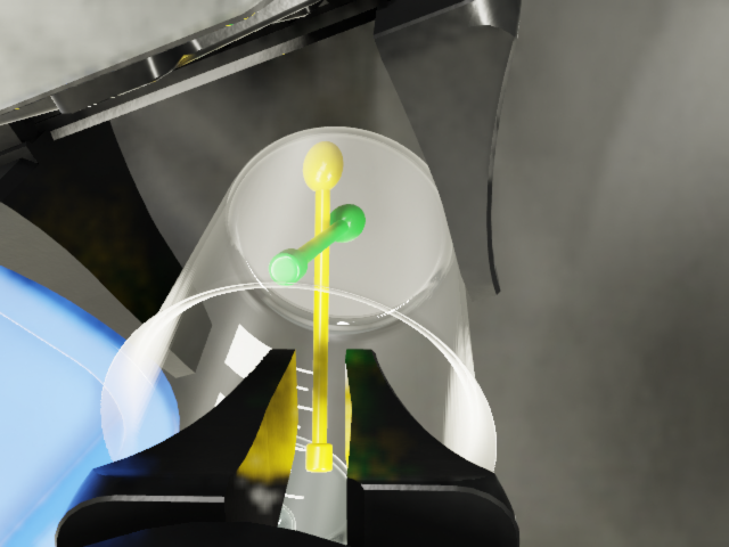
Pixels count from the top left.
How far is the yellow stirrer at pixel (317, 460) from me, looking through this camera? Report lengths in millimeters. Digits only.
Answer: 171
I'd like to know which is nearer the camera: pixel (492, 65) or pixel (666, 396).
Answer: pixel (492, 65)
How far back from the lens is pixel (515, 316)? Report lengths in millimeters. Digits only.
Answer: 228
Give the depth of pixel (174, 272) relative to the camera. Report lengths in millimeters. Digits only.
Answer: 187
